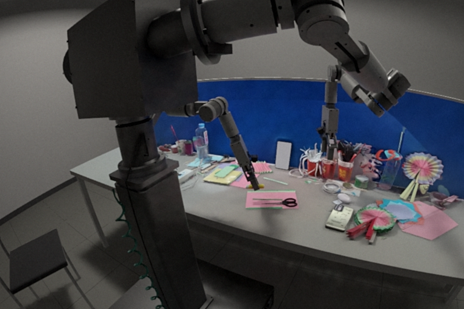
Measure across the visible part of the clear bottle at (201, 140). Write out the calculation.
Physical size ≈ 20.1 cm
Endpoints: (200, 128), (205, 163)
Size in the image = √((205 - 200)² + (163 - 128)²) = 35 px
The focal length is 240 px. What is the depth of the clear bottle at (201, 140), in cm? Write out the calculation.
Distance = focal length × physical size / size in the image = 240 × 20.1 / 35 = 137.8 cm
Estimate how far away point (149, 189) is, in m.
0.570
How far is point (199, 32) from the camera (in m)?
0.338
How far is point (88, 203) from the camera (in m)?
1.606
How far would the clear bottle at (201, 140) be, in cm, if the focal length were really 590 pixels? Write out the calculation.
Distance = focal length × physical size / size in the image = 590 × 20.1 / 35 = 338.8 cm
